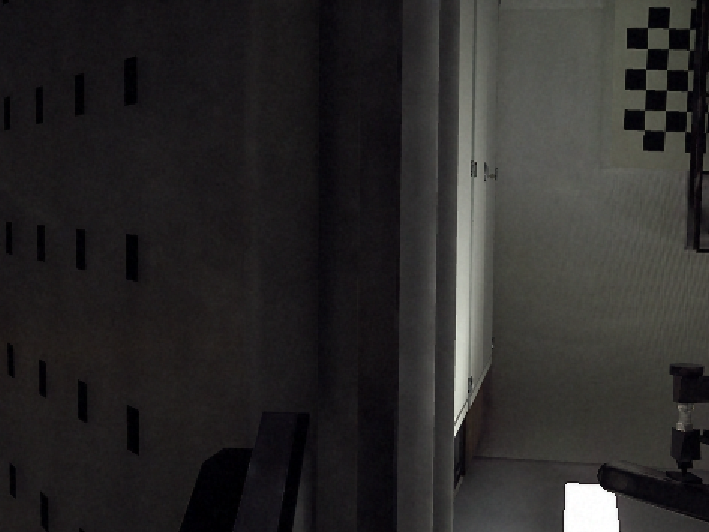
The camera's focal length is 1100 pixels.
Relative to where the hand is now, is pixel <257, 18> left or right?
left
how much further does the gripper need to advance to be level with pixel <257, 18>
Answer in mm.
41
